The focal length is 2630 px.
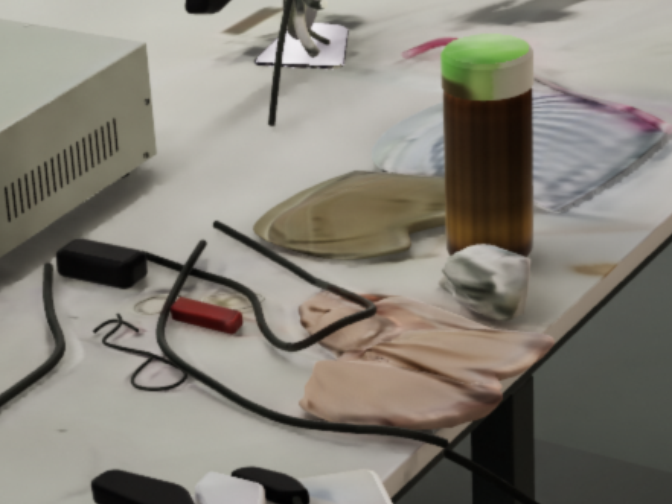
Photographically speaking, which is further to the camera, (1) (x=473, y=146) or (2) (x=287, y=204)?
(2) (x=287, y=204)

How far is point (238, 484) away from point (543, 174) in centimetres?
64.2

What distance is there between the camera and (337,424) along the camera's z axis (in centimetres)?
193.9

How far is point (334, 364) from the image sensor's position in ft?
6.450

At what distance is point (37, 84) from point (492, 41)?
406 millimetres

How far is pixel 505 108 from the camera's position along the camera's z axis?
2.118 m

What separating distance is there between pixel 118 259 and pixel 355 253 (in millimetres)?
200

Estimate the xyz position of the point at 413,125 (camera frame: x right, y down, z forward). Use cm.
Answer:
(7.2, -11.8, 245.5)

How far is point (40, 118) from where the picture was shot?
2.226m

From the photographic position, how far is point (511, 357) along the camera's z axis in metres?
2.007

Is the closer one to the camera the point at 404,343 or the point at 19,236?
the point at 404,343

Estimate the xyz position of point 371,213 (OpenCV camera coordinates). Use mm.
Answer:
(30, -33, 2251)

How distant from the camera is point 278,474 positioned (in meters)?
1.813

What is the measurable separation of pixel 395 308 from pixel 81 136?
0.361 metres

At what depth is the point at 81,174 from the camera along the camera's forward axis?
2295mm

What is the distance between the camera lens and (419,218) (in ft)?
7.374

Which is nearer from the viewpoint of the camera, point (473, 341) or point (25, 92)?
point (473, 341)
